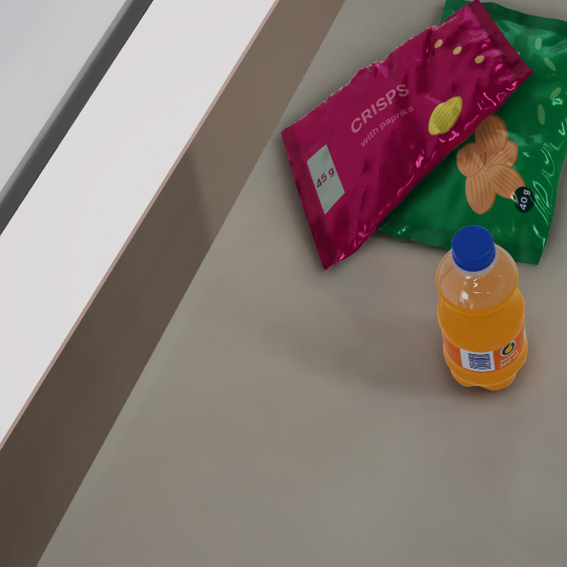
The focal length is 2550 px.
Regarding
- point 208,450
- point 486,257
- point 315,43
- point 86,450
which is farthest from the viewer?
point 315,43

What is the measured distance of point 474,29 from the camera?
6.297 feet

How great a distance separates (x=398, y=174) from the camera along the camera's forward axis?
1877mm

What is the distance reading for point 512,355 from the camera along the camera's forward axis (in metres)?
1.777

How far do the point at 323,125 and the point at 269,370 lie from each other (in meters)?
0.201

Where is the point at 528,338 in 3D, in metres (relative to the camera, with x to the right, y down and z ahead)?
(0.176, 0.040, 1.829)

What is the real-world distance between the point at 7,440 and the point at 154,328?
27.0 cm

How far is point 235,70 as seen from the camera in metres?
2.488

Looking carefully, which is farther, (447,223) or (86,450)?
(86,450)

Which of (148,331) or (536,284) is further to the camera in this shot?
(148,331)

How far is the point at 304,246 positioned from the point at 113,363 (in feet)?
1.988

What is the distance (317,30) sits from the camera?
2647 mm

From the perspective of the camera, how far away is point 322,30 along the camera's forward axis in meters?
2.660

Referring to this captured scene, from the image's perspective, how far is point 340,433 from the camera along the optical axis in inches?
71.22

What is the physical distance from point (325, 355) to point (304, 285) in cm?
6.2

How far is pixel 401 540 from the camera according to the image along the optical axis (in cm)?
175.9

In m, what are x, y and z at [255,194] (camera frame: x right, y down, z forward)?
(-0.021, -0.067, 1.924)
